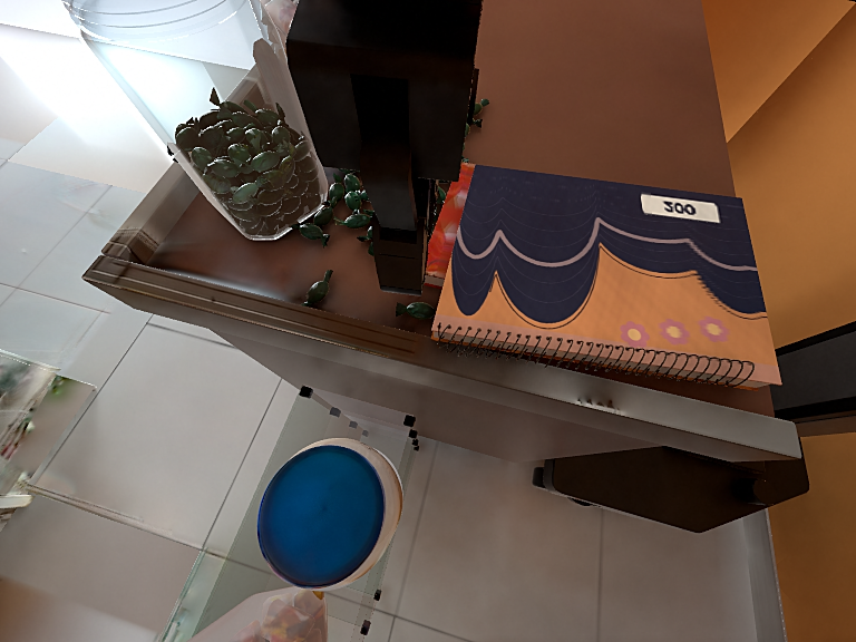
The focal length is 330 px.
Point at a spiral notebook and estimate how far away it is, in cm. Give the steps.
Pixel: (563, 287)
Opposite edges: (450, 258), (763, 297)
Size in the image = √((763 - 450)² + (297 - 258)²) = 315 px
Actual size ≈ 27.5 cm
Distance from the camera = focal length · actual size / size in the image = 330 · 27.5 / 315 = 28.8 cm
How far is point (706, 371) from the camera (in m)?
0.257
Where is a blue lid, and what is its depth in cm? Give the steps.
Pixel: (312, 542)
Opposite edges: (266, 489), (376, 544)
Size in the image = √((376 - 266)² + (544 - 489)²) = 123 px
Actual size ≈ 11.9 cm
Distance from the camera = focal length · actual size / size in the image = 330 · 11.9 / 123 = 31.9 cm
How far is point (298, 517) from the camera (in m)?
0.308
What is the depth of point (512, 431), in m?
0.553
